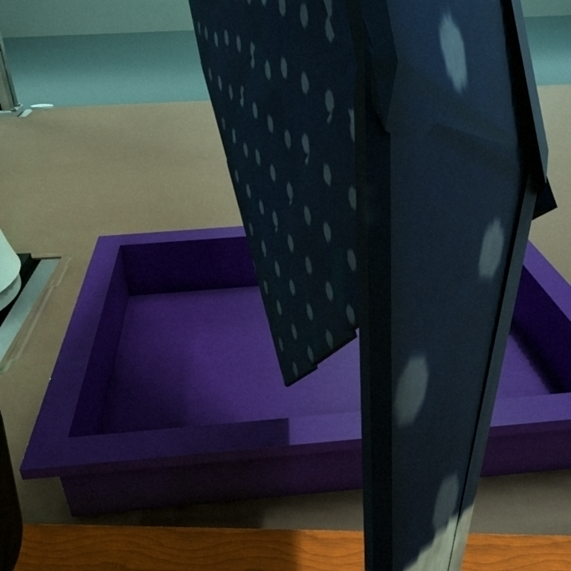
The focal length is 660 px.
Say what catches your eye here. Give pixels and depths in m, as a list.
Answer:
- polka dot cloth (368,142): 0.063 m

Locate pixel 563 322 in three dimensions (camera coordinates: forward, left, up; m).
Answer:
(0.468, -0.199, -0.026)

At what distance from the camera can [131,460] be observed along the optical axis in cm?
36.0

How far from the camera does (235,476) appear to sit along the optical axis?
39.3 cm

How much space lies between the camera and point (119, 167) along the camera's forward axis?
2.997 ft

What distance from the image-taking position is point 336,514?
15.51 inches

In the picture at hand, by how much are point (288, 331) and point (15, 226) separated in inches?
20.16

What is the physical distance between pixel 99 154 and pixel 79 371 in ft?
1.990

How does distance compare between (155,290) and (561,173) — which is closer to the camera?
(155,290)

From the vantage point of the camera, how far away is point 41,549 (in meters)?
0.295

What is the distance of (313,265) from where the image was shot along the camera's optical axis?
0.984 feet

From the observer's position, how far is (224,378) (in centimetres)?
50.1

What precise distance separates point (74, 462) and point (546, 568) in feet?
0.792

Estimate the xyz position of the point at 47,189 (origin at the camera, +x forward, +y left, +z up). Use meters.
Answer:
(0.854, 0.309, 0.125)

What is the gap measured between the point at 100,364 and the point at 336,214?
0.905ft

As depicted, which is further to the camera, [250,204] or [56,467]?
[250,204]

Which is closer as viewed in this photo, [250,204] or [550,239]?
[250,204]

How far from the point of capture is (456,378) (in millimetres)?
88
